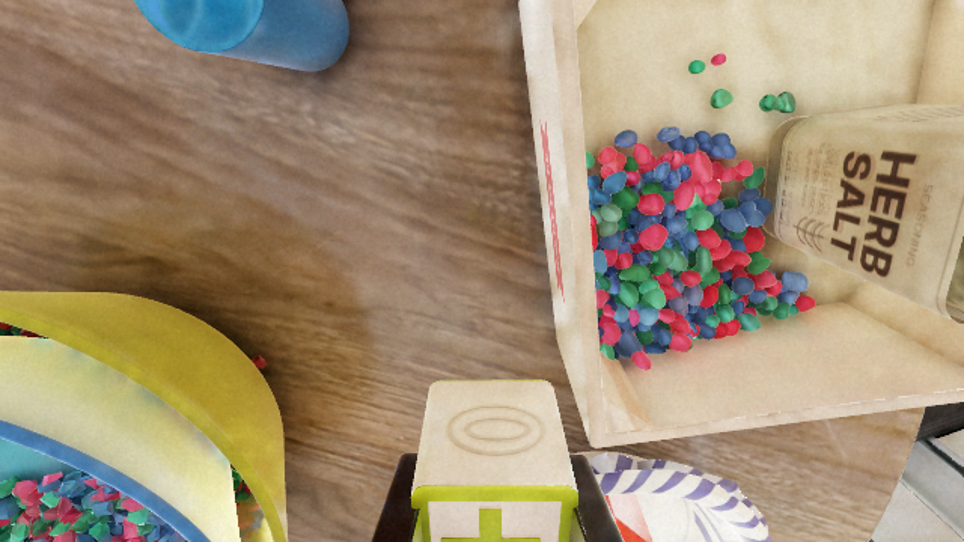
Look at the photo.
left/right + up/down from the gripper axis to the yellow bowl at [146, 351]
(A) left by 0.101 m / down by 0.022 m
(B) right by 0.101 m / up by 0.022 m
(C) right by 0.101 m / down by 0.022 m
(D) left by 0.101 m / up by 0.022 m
D
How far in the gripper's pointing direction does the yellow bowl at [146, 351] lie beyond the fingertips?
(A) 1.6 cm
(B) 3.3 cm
B
